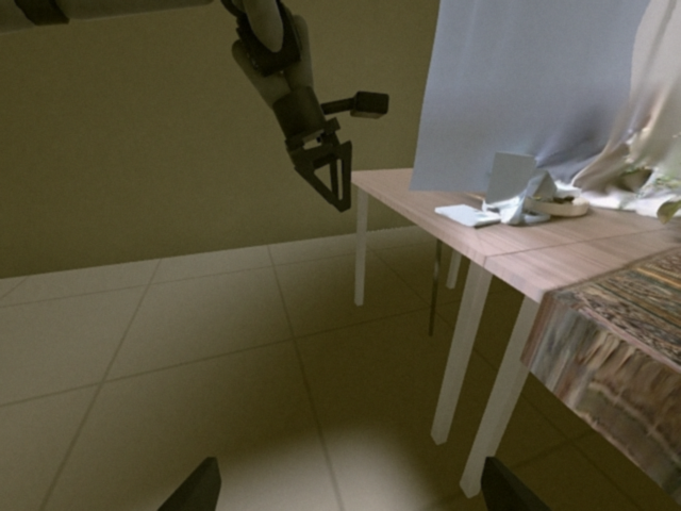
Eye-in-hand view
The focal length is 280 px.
How far does the camera sit from the grey angular block located at (519, 177)? Report lengths in centimetres. Number only.
67.5
What's the camera depth reading for the spot at (435, 273)? Report lengths in centimetres. Number only.
125.9
Is the flat white square located at (497, 213) or is the spot at (320, 153) the farther one from the camera?
flat white square located at (497, 213)
Assess if the spot at (179, 499) is at a larger distance from the camera than the spot at (488, 202). Return a boolean.
false
Guess how far the spot at (29, 18) is from the lens. Report lengths in centimetres. Number only.
21.2
Q: distance between the grey angular block located at (519, 177) and the flat white square located at (497, 213)? Report lengths in centimetres. Number only.
10.1
